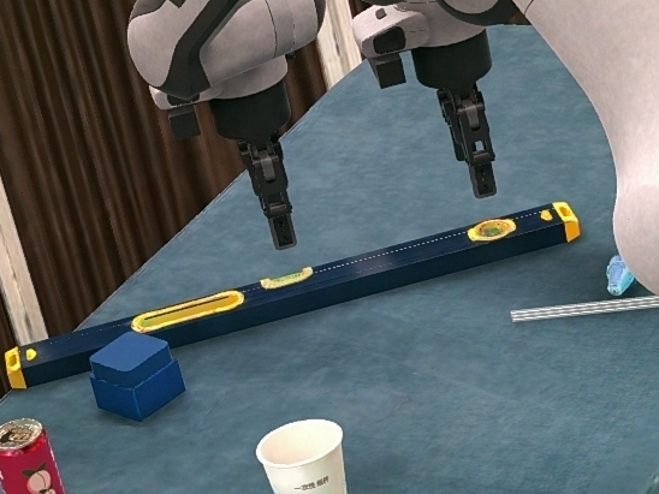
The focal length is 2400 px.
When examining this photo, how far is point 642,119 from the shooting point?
1.644 m

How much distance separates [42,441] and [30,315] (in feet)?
3.112

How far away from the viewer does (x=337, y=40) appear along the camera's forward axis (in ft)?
10.160

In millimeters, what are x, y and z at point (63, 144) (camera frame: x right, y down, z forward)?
(-333, -128, 3001)

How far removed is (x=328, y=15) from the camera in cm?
307.8

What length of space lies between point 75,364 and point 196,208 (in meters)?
0.770

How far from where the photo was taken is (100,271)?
308.5cm

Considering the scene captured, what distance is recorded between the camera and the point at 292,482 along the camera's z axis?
200.1cm

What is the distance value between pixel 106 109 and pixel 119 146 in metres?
0.053

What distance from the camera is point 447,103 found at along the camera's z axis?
2.319 m

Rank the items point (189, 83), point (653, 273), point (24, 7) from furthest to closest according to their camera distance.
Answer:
point (24, 7), point (189, 83), point (653, 273)

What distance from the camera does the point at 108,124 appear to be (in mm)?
3015

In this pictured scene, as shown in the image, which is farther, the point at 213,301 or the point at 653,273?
the point at 213,301

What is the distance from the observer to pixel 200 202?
10.201 ft

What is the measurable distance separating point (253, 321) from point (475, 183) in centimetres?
26.1

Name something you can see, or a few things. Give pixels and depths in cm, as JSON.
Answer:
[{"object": "red drink can", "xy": [17, 445], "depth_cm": 211.3}, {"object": "clear plastic tube", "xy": [616, 307], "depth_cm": 225.6}, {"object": "blue block", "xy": [122, 375], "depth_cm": 224.5}, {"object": "white paper cup", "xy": [310, 477], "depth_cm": 200.0}]

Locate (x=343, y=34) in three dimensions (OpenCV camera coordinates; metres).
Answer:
(0.018, -0.274, 3.094)

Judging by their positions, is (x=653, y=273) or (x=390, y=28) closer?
(x=653, y=273)
